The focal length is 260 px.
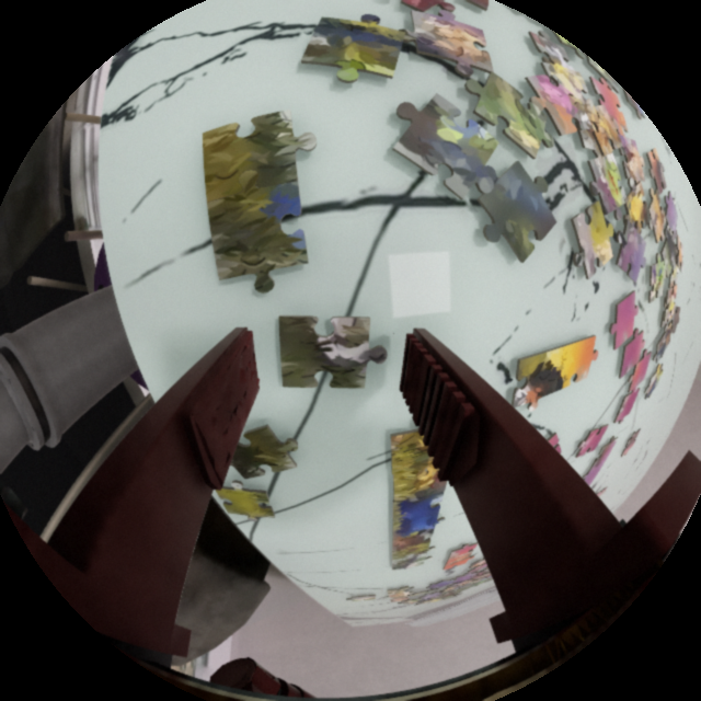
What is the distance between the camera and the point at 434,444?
0.182ft

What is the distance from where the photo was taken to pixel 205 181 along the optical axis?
6.4cm

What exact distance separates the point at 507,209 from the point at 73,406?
1.441ft

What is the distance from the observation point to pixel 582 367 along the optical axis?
108 millimetres

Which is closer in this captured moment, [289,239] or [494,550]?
[494,550]

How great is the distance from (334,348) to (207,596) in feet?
2.155

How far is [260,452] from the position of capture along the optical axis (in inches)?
4.31

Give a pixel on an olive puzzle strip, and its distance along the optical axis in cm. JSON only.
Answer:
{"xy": [234, 182], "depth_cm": 6.6}

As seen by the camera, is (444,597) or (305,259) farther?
(444,597)

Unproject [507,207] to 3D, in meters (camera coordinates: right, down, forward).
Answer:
(0.058, -0.053, 0.075)

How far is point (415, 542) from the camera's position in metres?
0.161

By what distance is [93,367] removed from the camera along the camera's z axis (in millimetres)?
226

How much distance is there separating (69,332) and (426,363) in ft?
1.304

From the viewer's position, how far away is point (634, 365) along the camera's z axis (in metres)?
0.116

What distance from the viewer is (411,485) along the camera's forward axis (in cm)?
12.7

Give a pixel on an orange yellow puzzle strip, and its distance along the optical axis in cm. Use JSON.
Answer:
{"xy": [536, 370], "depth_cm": 10.4}

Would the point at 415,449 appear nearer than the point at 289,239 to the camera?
No

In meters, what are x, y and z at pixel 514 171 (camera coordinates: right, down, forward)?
(0.062, -0.068, 0.069)
